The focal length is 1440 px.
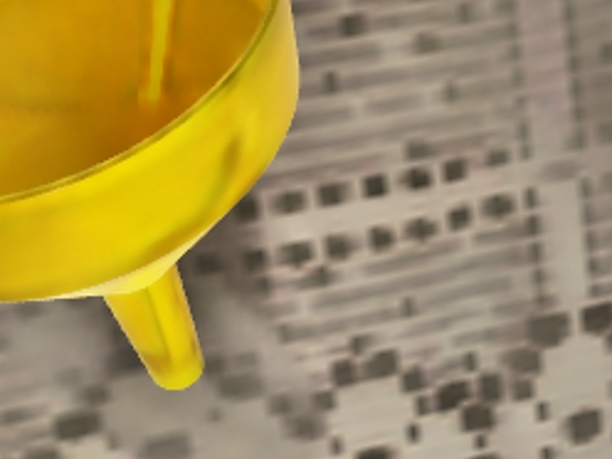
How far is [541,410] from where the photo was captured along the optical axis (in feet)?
0.657

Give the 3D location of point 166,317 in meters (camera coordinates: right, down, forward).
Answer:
(-0.016, 0.010, 0.170)

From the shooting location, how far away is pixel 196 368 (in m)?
0.180

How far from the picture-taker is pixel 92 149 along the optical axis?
0.555ft

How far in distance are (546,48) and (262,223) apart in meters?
0.043

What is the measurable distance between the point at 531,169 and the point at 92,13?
0.061m

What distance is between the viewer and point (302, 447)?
0.639 feet

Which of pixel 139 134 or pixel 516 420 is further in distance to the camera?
pixel 516 420

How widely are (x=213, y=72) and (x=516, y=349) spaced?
6.2 centimetres

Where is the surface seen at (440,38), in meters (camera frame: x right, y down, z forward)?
(0.017, -0.024, 0.181)

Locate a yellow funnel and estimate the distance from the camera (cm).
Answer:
(136,55), 16.7 cm

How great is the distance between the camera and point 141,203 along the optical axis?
0.128 metres

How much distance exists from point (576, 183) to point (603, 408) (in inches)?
1.31

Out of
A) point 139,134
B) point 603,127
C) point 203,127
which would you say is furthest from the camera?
point 603,127

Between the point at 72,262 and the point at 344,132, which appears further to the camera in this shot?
the point at 344,132

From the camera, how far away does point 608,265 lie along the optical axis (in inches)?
7.70

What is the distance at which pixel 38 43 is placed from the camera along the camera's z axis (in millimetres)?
168

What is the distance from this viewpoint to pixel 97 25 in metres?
0.167
